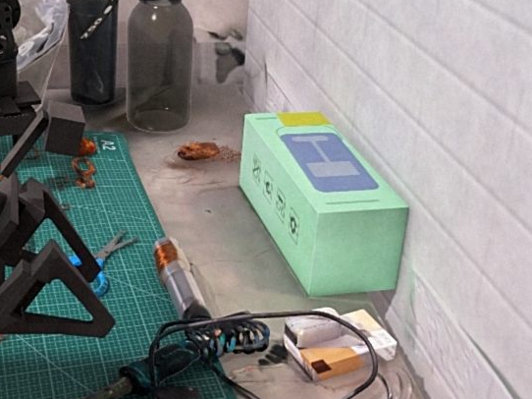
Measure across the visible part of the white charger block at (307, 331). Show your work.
Actual size: about 5.6 cm
Edge pixels: (284, 331), (340, 331)
Size in the image = 340 - 284 = 56 px
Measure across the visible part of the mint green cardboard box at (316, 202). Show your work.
Actual size: about 15.7 cm
Edge pixels: (268, 233), (372, 168)
Size in the image = sqrt((372 - 268)^2 + (233 - 168)^2) = 123 px
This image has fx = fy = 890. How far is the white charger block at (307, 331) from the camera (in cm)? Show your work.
Depth = focal length * actual size / size in the image = 890 * 5.6 / 56 = 89.0 cm
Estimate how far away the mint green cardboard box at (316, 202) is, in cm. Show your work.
Depth = focal length * actual size / size in the image = 890 * 15.7 / 123 = 113.6 cm
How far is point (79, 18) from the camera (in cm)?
139.2
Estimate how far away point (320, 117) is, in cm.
119.5
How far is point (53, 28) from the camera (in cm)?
134.9
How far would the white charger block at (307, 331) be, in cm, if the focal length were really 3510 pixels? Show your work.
Depth = focal length * actual size / size in the image = 3510 * 5.6 / 56 = 351.0 cm
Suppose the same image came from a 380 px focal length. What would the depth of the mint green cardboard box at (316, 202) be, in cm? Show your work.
Depth = focal length * actual size / size in the image = 380 * 15.7 / 123 = 48.5 cm
